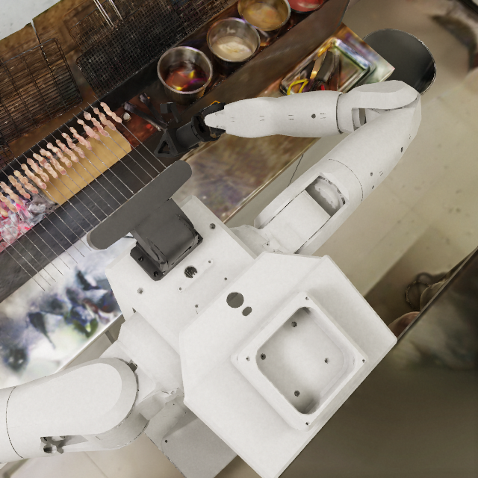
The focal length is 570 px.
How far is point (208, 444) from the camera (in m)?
1.933
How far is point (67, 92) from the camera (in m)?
1.885
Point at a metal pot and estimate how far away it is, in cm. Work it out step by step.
Location: (177, 73)
Endpoints: (164, 89), (206, 56)
Size in the image = √((206 − 164)² + (89 − 56)²) = 53 px
Real size ≈ 15.7 cm
Distance = focal length × real size ÷ size in the image = 570 × 15.7 ÷ 53 = 168.8 cm
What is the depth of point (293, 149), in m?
1.912
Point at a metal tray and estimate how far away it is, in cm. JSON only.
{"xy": [351, 72], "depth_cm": 203.3}
